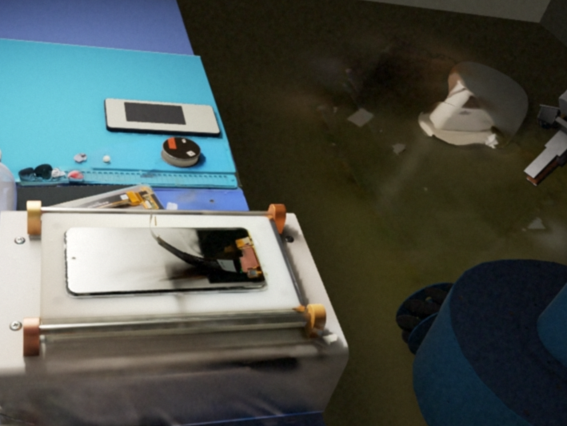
From the lens, the white machine near column 218, row 361 is about 50.8 centimeters away.
Between point column 91, row 293 and the spool near column 175, row 157, the one closer to the camera is point column 91, row 293.
Of the two, point column 516, row 327 and the phone display near column 102, row 249, the one nearest the camera is the phone display near column 102, row 249.
The straight-line distance between the spool near column 175, row 157 and point column 175, row 328 is 34.1 centimeters.
Between the phone display near column 102, row 249 and the white machine near column 218, row 361, the distance is 13.1 centimeters.
In the depth comparison of point column 309, row 271 and point column 175, row 328, the closer one is point column 175, row 328.
The range from the camera to point column 85, row 133 is 83.4 centimeters.
